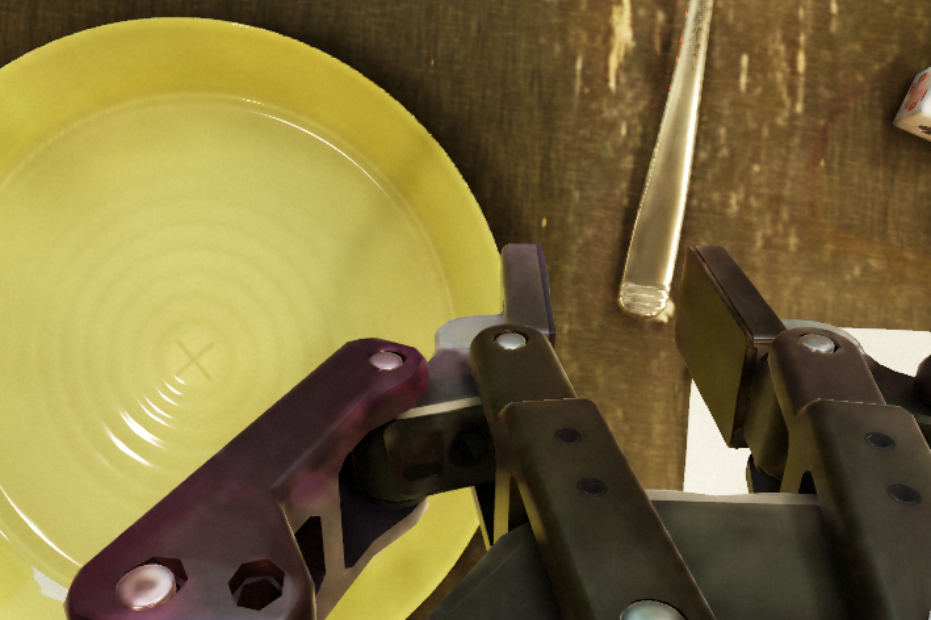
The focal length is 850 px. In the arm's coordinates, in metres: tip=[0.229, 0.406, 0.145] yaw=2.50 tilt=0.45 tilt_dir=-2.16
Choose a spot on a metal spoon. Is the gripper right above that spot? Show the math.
Metal spoon: pixel (646, 235)
Going straight down, the gripper lands at: (567, 286)
Error right in the image ≈ 0.021 m
Error up in the image ≈ 0.014 m
Image right, in the arm's axes = (cos(yaw), sin(yaw)) = (cos(2.50), sin(2.50)) = (-0.801, 0.598)
Image up, in the arm's axes = (-sin(yaw), cos(yaw)) = (-0.598, -0.801)
Move = error right · image right + error up · image up = 0.021 · (-0.801, 0.598) + 0.014 · (-0.598, -0.801) = (-0.025, 0.001) m
Target = tip + move = (0.229, 0.406) + (-0.025, 0.001) = (0.204, 0.407) m
Length of the move = √((-0.025)² + 0.001²) = 0.025 m
Lined up (within 0.02 m)? 0.025 ≥ 0.02, so no
